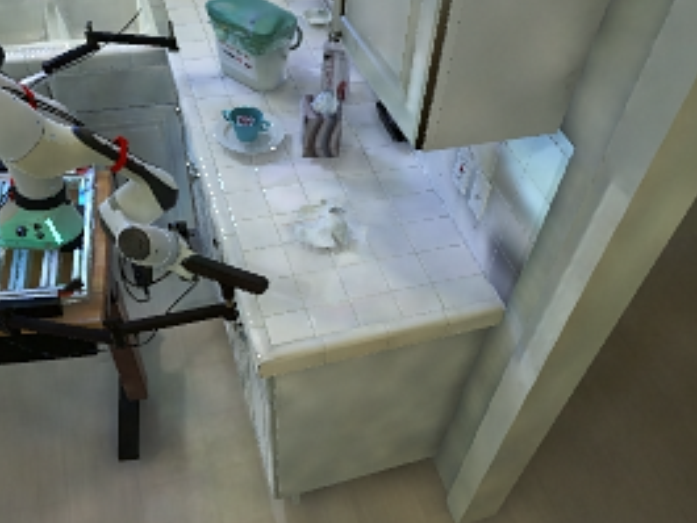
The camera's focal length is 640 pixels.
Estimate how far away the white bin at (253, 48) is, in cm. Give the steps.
True span ≈ 25.8 cm
Edges: (227, 75), (267, 0)
Apparent span = √((267 - 227)² + (75 - 0)²) = 85 px
Distance from the camera = focal length × true span / apparent span = 640 × 25.8 / 85 = 194.3 cm
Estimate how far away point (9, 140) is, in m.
1.127
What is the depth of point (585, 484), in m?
2.367
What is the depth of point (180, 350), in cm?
254.7
